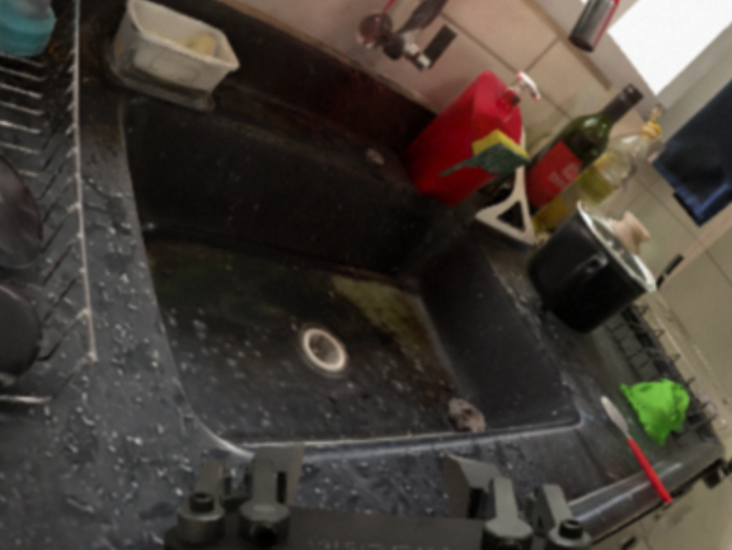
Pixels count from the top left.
Looking through the camera, the red soap dispenser located at (x=449, y=144) is about 29.0 inches away.
Seen from the camera, of the white tub located at (x=187, y=60) and the surface at (x=520, y=170) the further one is the surface at (x=520, y=170).
From the viewpoint of this photo, the glass pot lid located at (x=617, y=233) is 31.1 inches away.
The real-world distance between the black milk pot located at (x=595, y=284) and the black sink basin located at (x=379, y=220) is approximately 12.2 inches.
The photo places the black sink basin located at (x=379, y=220) at a depth of 29.9 inches.
The scene depth at the black milk pot located at (x=595, y=284) is 30.6 inches.
Out of the dark green wine bottle located at (x=570, y=153) and the surface at (x=248, y=377), the one further from the camera is the dark green wine bottle located at (x=570, y=153).
